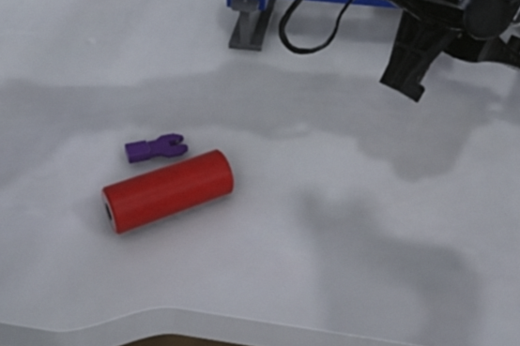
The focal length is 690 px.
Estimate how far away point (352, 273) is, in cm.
40.2
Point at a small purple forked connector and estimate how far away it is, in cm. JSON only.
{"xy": [143, 149], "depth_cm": 46.9}
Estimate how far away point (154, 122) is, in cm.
50.6
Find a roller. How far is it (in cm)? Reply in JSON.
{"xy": [191, 185], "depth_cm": 42.0}
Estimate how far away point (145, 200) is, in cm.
40.8
